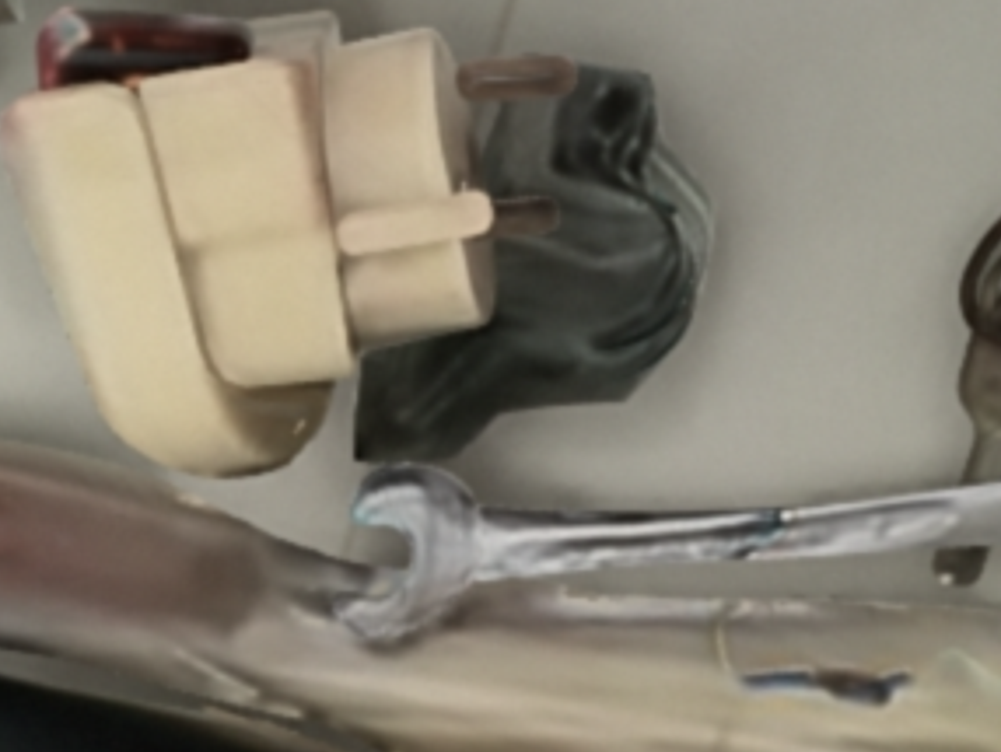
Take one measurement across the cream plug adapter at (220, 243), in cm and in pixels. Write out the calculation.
Real span: about 5.7 cm
Opposite edges: (31, 241), (493, 248)
Span in pixels = sqrt((493 - 31)^2 + (248 - 241)^2) = 462 px
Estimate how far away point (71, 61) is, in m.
0.153
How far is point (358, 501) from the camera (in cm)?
21.2
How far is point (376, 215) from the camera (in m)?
0.157
